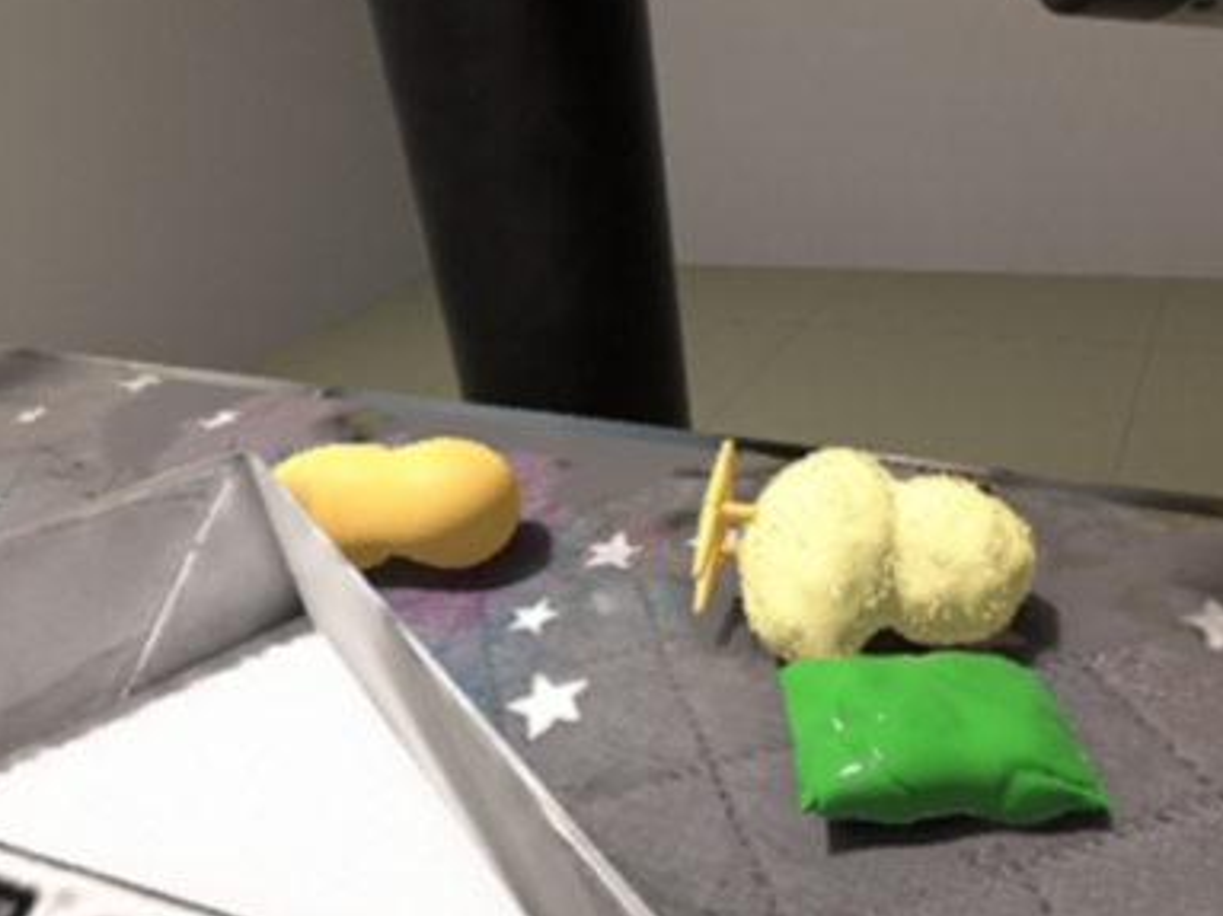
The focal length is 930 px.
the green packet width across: 4 cm
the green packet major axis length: 7 cm
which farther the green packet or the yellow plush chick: the yellow plush chick
